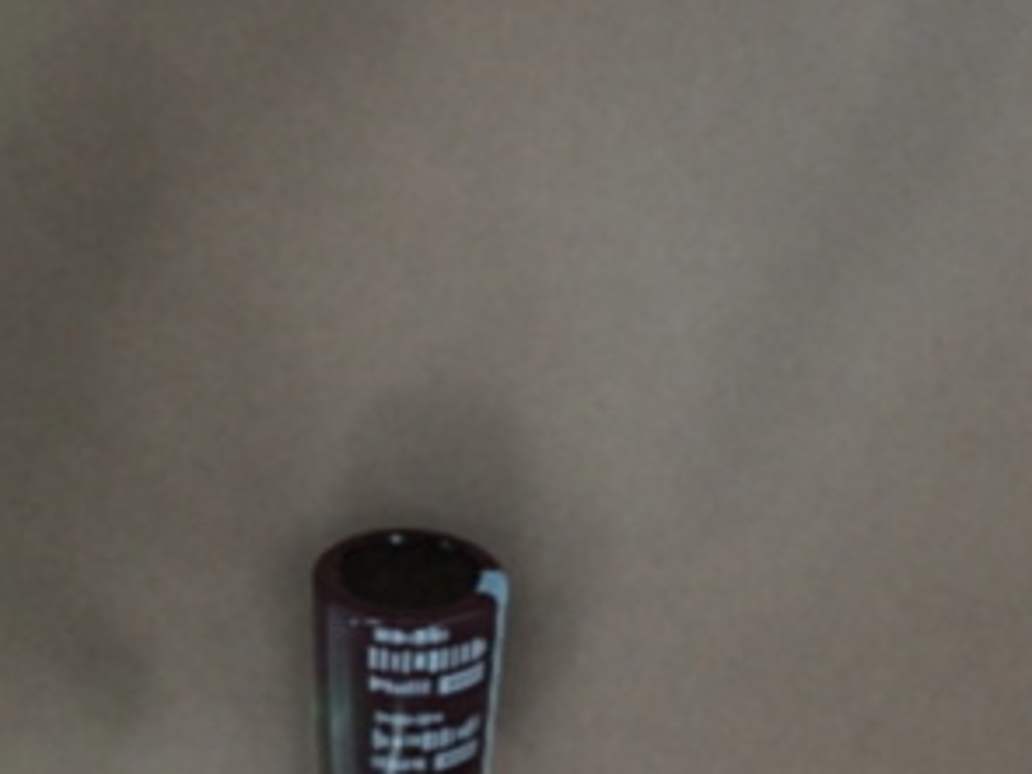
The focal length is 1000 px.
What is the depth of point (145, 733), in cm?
20.3
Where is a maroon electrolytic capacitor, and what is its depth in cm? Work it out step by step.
Position in the image: (414, 754)
Opposite edges: (311, 710), (492, 710)
Size in the image = 492 − 311 = 181 px
Actual size ≈ 3.1 cm
Depth = focal length × actual size / size in the image = 1000 × 3.1 / 181 = 17.1 cm
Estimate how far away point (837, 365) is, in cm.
16.3
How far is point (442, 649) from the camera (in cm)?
15.3
